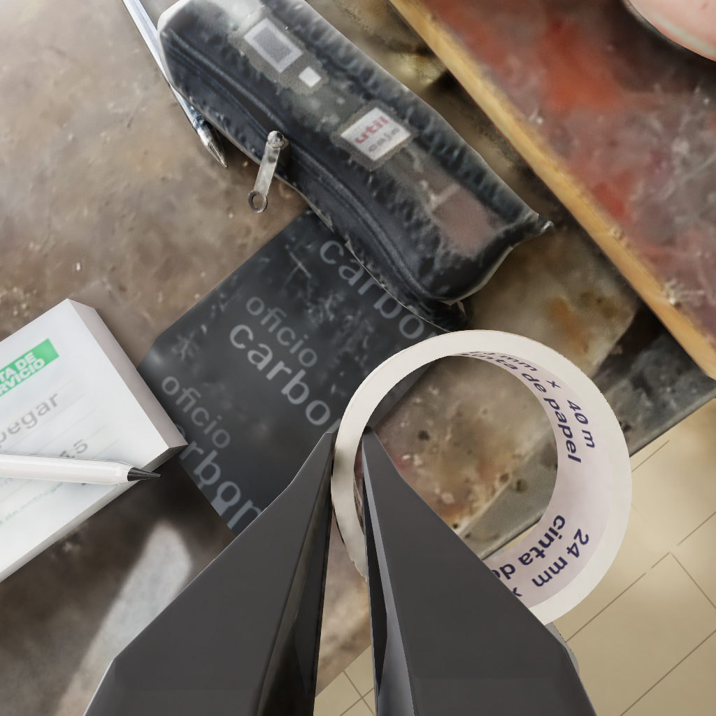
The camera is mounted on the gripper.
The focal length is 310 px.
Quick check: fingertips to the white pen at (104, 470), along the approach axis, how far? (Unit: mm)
13 millimeters.

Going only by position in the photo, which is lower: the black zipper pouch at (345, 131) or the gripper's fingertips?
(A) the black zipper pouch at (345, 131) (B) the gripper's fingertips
B

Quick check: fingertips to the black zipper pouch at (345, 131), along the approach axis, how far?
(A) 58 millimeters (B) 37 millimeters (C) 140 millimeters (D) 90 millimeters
D

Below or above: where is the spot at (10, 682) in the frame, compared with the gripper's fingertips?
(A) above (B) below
B

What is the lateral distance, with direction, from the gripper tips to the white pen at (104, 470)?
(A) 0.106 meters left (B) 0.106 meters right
A

